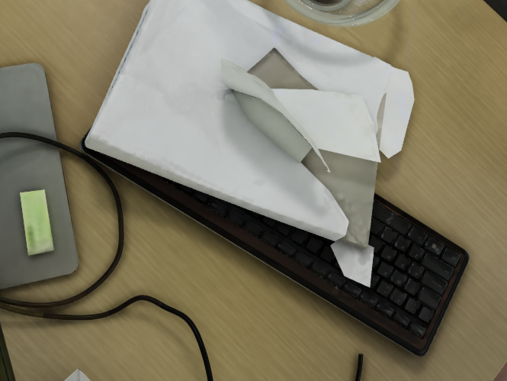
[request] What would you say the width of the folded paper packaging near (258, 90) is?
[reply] 30.6 cm
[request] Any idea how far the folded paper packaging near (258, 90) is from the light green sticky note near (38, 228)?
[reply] 27.7 cm
